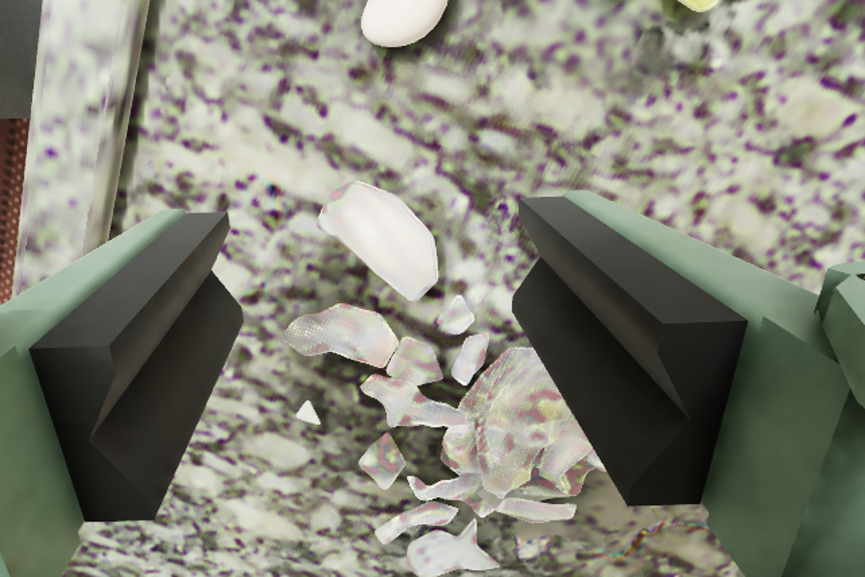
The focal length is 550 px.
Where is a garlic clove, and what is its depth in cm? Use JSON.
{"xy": [388, 232], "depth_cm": 13.1}
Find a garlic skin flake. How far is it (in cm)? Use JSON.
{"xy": [516, 433], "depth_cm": 15.5}
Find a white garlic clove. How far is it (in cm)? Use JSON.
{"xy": [402, 22], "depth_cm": 11.7}
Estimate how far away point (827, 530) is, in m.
0.043
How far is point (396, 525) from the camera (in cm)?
18.3
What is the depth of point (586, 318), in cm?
7.7
